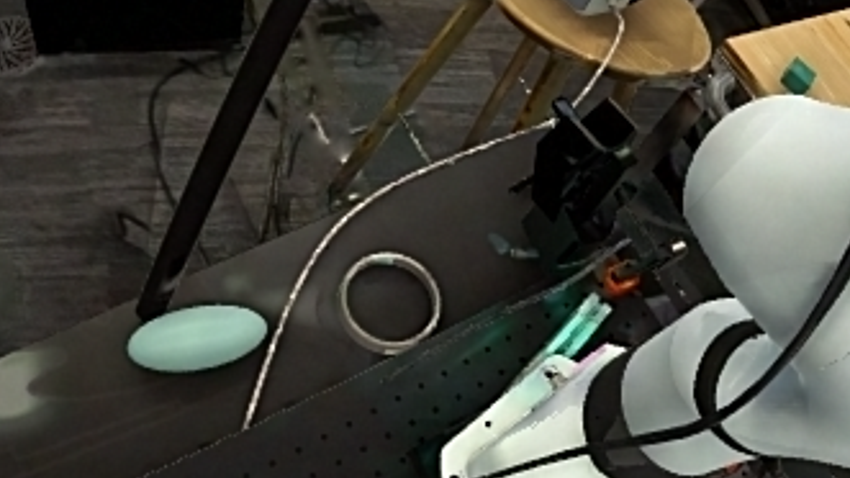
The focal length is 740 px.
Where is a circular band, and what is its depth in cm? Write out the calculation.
Position in the image: (353, 330)
Opposite edges: (352, 267), (426, 341)
Apparent size = sqrt((426 - 352)**2 + (341 - 267)**2) = 105 px
Actual size ~ 9.8 cm
Distance from the camera = focal length * actual size / apparent size = 740 * 9.8 / 105 = 69.1 cm
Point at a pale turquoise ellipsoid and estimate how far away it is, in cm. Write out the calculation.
Position in the image: (214, 327)
Opposite edges: (128, 349), (266, 326)
Apparent size = sqrt((266 - 128)**2 + (349 - 326)**2) = 140 px
Actual size ~ 12.1 cm
Distance from the camera = focal length * actual size / apparent size = 740 * 12.1 / 140 = 64.0 cm
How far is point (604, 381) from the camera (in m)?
0.516
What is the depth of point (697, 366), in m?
0.421
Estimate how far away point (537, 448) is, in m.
0.529
